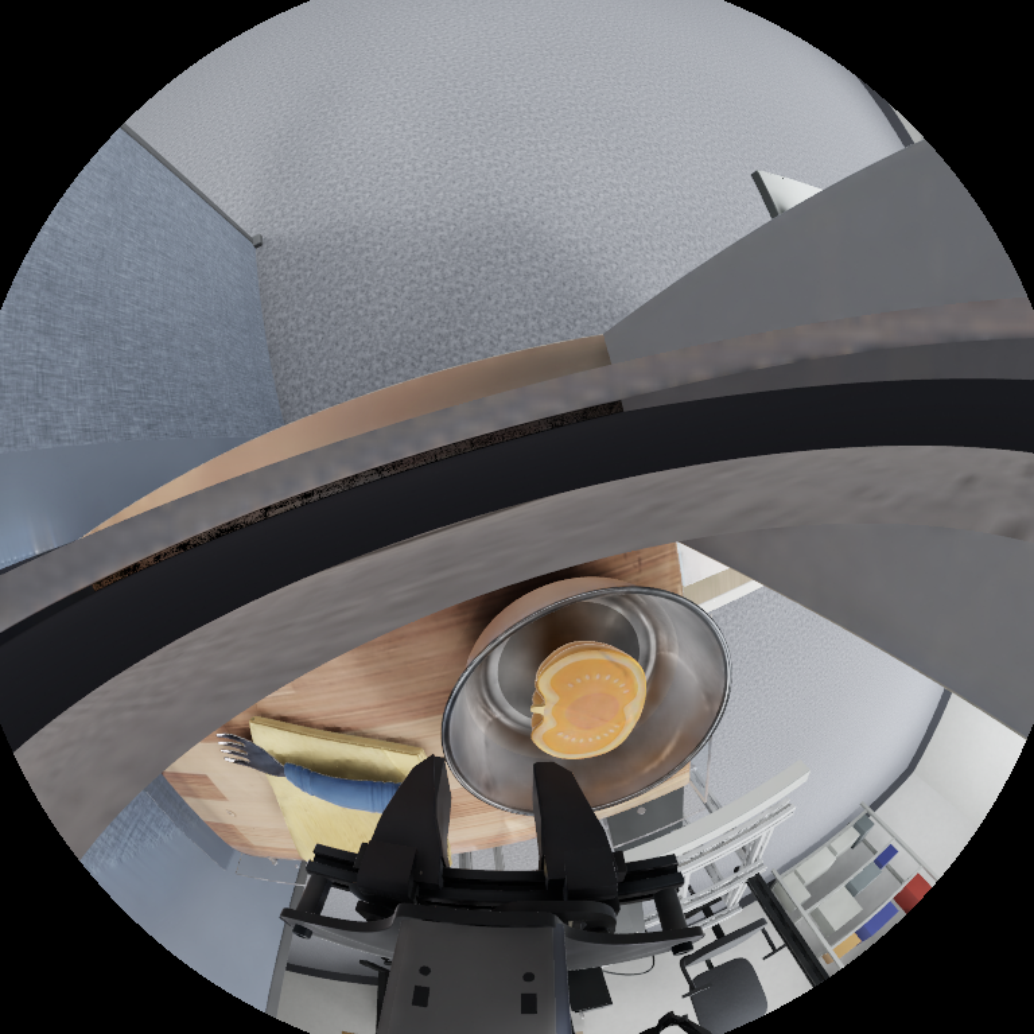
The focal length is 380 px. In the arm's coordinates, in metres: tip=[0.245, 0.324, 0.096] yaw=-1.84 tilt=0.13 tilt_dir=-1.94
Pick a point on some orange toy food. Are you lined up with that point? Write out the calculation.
Orange toy food: pixel (590, 690)
Spot straight below the gripper: (481, 685)
Gap right in the image ≈ 0.042 m
Gap up in the image ≈ 0.016 m
Image right, in the arm's axes = (cos(yaw), sin(yaw)) = (cos(-1.84), sin(-1.84)) = (-0.266, -0.964)
Image up, in the arm's axes = (-sin(yaw), cos(yaw)) = (0.964, -0.266)
Move = gap right * image right + gap up * image up = 0.042 * (-0.266, -0.964) + 0.016 * (0.964, -0.266) = (0.004, -0.045) m
Target = tip + move = (0.245, 0.324) + (0.004, -0.045) = (0.249, 0.279) m
Length of the move = sqrt(0.004^2 + (-0.045)^2) = 0.045 m
Lined up (within 0.02 m)? 0.045 >= 0.02, so no
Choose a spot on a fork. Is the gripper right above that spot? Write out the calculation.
Fork: pixel (333, 788)
Spot straight below the gripper: (481, 685)
Gap right in the image ≈ -0.081 m
Gap up in the image ≈ -0.055 m
Image right, in the arm's axes = (cos(yaw), sin(yaw)) = (cos(-1.84), sin(-1.84)) = (-0.266, -0.964)
Image up, in the arm's axes = (-sin(yaw), cos(yaw)) = (0.964, -0.266)
Move = gap right * image right + gap up * image up = -0.081 * (-0.266, -0.964) + (-0.055) * (0.964, -0.266) = (-0.031, 0.093) m
Target = tip + move = (0.245, 0.324) + (-0.031, 0.093) = (0.214, 0.417) m
Length of the move = sqrt((-0.031)^2 + 0.093^2) = 0.098 m
Lined up (within 0.02 m)? 0.098 >= 0.02, so no
